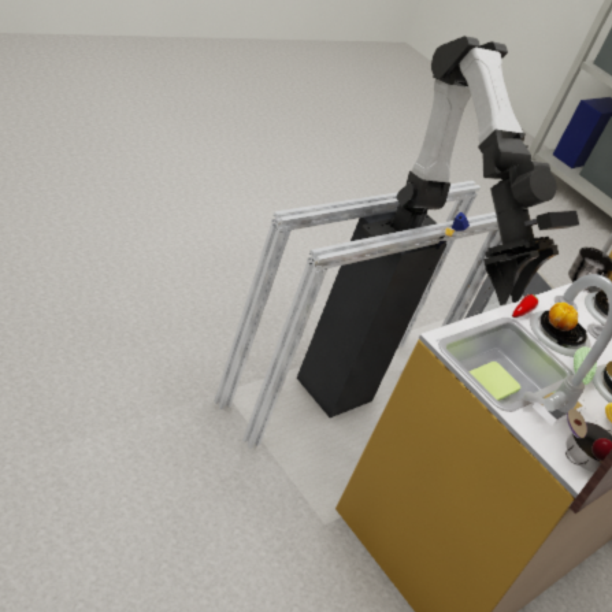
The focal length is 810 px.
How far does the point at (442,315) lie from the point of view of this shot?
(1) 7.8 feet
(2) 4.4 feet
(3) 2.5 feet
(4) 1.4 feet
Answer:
1
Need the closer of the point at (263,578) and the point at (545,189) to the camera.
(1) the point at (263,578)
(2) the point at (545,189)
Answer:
2
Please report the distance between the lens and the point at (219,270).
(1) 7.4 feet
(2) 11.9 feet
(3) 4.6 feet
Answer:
1
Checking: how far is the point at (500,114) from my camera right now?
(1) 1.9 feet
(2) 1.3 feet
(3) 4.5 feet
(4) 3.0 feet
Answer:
3
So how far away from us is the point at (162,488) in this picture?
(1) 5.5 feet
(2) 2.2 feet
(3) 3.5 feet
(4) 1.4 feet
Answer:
1
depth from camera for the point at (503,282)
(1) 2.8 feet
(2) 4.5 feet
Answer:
2
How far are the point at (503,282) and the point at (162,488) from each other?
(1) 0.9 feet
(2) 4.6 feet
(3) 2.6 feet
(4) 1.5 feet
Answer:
3
